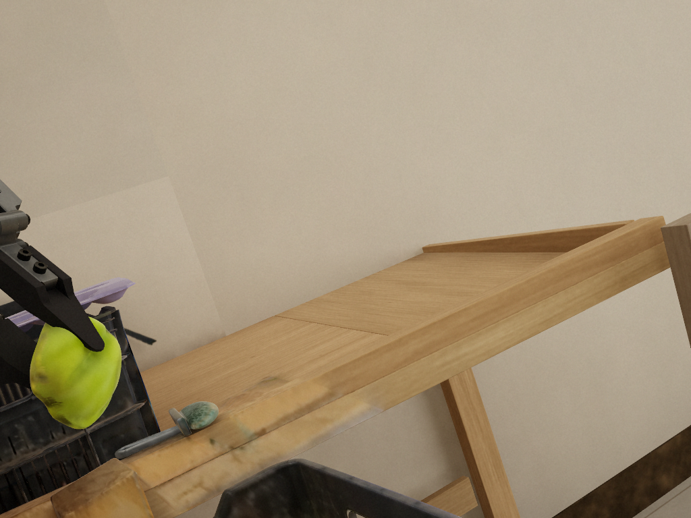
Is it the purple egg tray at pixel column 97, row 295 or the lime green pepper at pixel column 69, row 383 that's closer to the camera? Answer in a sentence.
When the purple egg tray at pixel column 97, row 295 and the lime green pepper at pixel column 69, row 383 are compared by distance to the camera, the closer is the lime green pepper.
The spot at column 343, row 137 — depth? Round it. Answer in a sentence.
From the lens, the spot at column 343, row 137 is about 1.9m away.
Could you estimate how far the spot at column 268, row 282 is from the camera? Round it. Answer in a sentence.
The spot at column 268, row 282 is at a depth of 1.8m.
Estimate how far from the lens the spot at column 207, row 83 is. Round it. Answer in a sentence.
The estimated depth of the spot at column 207, row 83 from the camera is 1.8m.
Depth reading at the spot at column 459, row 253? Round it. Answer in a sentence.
The spot at column 459, row 253 appears at a camera distance of 1.9m.
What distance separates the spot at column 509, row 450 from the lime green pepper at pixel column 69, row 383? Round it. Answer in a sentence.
In the real scene, the spot at column 509, row 450 and the lime green pepper at pixel column 69, row 383 are separated by 1.9m, point to point.
